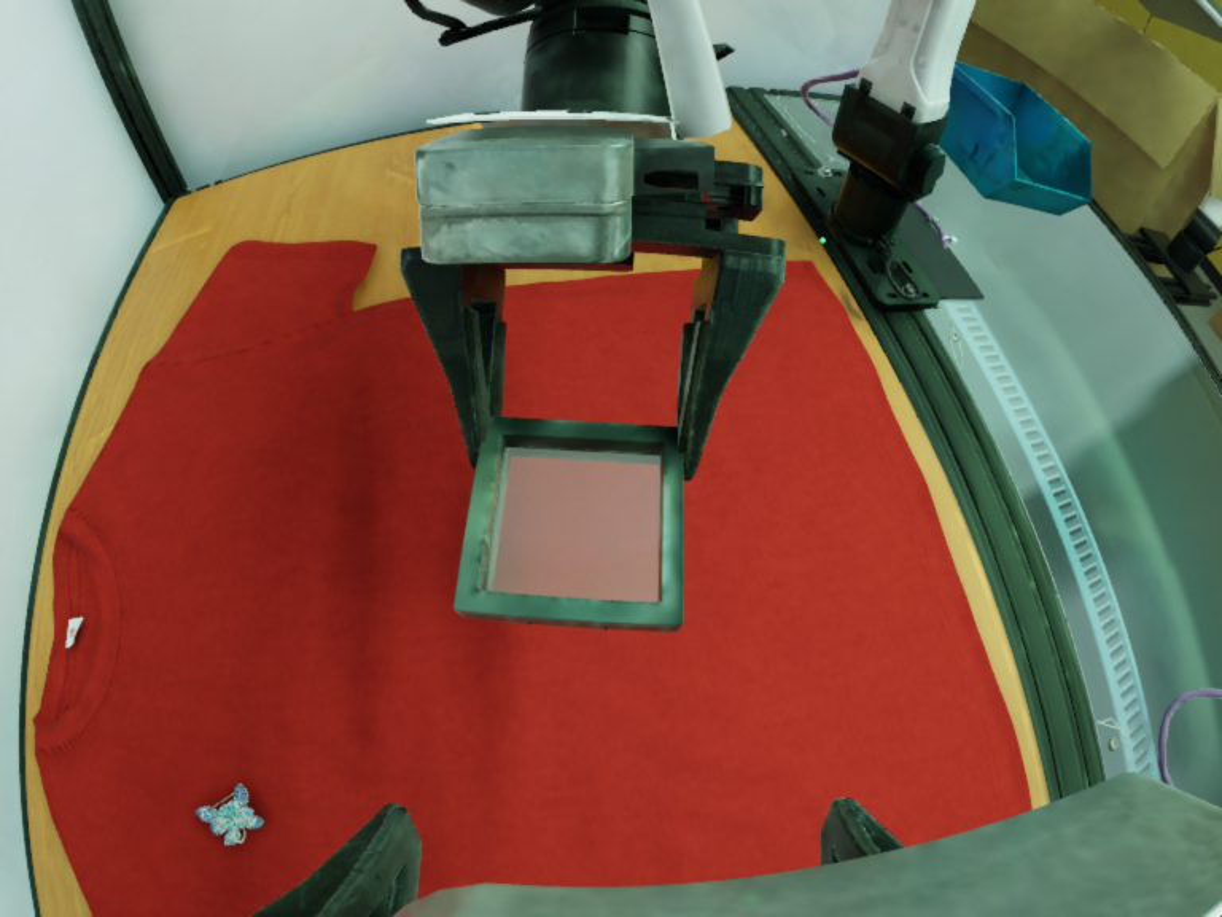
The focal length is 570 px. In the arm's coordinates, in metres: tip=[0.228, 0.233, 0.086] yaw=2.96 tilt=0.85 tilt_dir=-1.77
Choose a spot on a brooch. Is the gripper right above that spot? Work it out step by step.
Brooch: pixel (236, 811)
Spot straight below the gripper: (604, 786)
Offset right in the picture ≈ -0.204 m
Offset up in the picture ≈ -0.041 m
Picture right, in the arm's axes = (cos(yaw), sin(yaw)) = (cos(2.96), sin(2.96)) = (-0.984, 0.181)
Picture up, in the arm's axes = (-sin(yaw), cos(yaw)) = (-0.181, -0.984)
Move = offset right × picture right + offset up × picture up = -0.204 × (-0.984, 0.181) + (-0.041) × (-0.181, -0.984) = (0.208, 0.003) m
Target = tip + move = (0.228, 0.233) + (0.208, 0.003) = (0.436, 0.236) m
Distance to move = √(0.208² + 0.003²) = 0.208 m
Lined up (within 0.02 m)? 0.208 ≥ 0.02, so no
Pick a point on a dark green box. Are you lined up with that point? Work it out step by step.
Dark green box: pixel (576, 484)
Spot straight below the gripper: (604, 786)
Offset right in the picture ≈ -0.013 m
Offset up in the picture ≈ 0.106 m
Picture right, in the arm's axes = (cos(yaw), sin(yaw)) = (cos(2.96), sin(2.96)) = (-0.984, 0.181)
Picture up, in the arm's axes = (-sin(yaw), cos(yaw)) = (-0.181, -0.984)
Move = offset right × picture right + offset up × picture up = -0.013 × (-0.984, 0.181) + 0.106 × (-0.181, -0.984) = (-0.006, -0.107) m
Target = tip + move = (0.228, 0.233) + (-0.006, -0.107) = (0.222, 0.126) m
Distance to move = √((-0.006)² + (-0.107)²) = 0.107 m
Lined up (within 0.02 m)? 0.107 ≥ 0.02, so no
